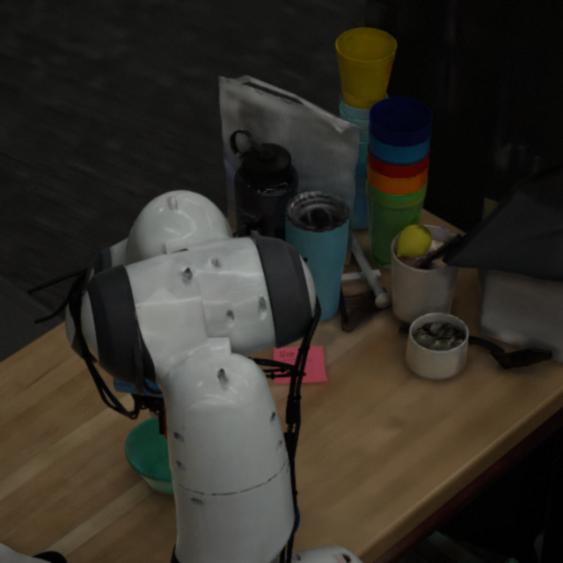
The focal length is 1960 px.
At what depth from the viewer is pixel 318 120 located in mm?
2747

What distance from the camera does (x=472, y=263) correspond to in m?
2.662

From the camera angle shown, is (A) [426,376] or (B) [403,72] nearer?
(A) [426,376]

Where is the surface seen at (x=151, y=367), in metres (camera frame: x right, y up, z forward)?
(-0.118, -0.078, 1.782)

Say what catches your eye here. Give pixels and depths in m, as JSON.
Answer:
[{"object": "small whitish container", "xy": [430, 367], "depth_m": 2.692}, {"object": "navy cup", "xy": [407, 118], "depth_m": 2.795}, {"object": "blue cup", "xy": [383, 155], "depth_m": 2.745}, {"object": "yellow cup", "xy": [362, 90], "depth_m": 2.779}, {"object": "dark brown block", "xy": [367, 310], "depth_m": 2.811}]

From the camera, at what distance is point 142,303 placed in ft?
5.837

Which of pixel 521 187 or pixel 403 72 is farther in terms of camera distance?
pixel 403 72

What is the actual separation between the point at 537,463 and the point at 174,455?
6.013 feet

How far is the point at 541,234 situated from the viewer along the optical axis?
105.47 inches

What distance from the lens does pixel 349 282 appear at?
286.5 centimetres

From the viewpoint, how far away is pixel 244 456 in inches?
69.22

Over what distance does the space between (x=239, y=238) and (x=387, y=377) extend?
2.967ft

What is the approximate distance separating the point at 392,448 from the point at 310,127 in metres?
0.476

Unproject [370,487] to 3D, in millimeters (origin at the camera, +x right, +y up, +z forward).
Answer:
(116, -269, 2554)

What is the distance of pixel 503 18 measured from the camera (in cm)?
303.8

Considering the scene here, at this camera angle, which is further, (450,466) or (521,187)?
(521,187)

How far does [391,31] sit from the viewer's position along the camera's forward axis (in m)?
3.156

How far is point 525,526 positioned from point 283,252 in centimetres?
197.4
